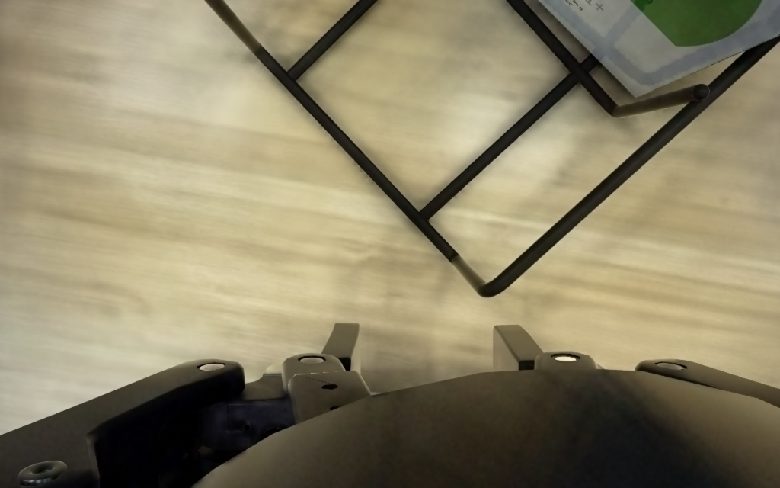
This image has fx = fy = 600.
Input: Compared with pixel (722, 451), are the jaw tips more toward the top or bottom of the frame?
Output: Top.
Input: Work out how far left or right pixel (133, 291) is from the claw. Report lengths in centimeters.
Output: 9.2 cm left.
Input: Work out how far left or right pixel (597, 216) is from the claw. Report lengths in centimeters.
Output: 5.5 cm right.
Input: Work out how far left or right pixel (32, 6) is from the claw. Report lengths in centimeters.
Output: 12.0 cm left.
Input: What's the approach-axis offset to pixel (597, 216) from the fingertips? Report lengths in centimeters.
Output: About 2.5 cm.
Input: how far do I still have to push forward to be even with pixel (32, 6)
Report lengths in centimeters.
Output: About 2.7 cm.
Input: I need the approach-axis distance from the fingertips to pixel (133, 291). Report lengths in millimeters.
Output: About 27 mm.
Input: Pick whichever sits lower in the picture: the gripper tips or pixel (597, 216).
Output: The gripper tips.
